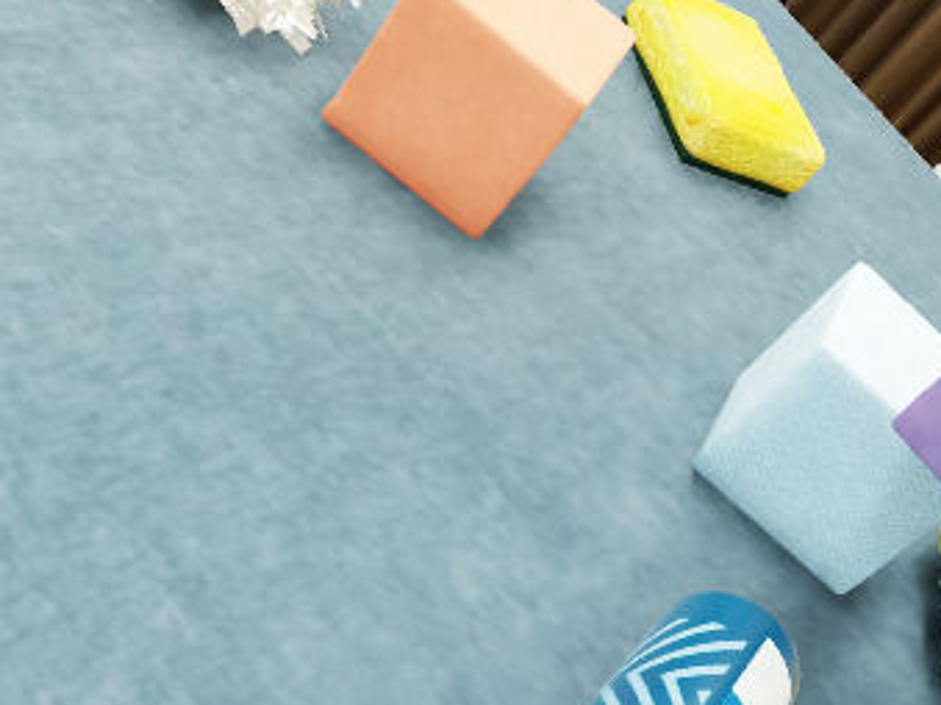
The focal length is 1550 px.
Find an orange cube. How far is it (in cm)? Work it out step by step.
Location: (481, 59)
Edges: (394, 6), (560, 139)
Span in the image = √((560 - 394)² + (139 - 6)²) = 213 px
Real span ≈ 7.0 cm
Distance from the camera = focal length · real span / span in the image = 1550 · 7.0 / 213 = 50.9 cm
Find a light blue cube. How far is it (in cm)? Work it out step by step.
Location: (842, 500)
Edges: (766, 350), (937, 521)
Span in the image = √((937 - 766)² + (521 - 350)²) = 242 px
Real span ≈ 8.8 cm
Distance from the camera = focal length · real span / span in the image = 1550 · 8.8 / 242 = 56.4 cm
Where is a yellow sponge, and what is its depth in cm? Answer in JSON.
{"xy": [720, 106], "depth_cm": 66.7}
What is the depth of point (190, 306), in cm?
44.3
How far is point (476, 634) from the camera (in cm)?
42.7
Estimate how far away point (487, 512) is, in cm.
46.1
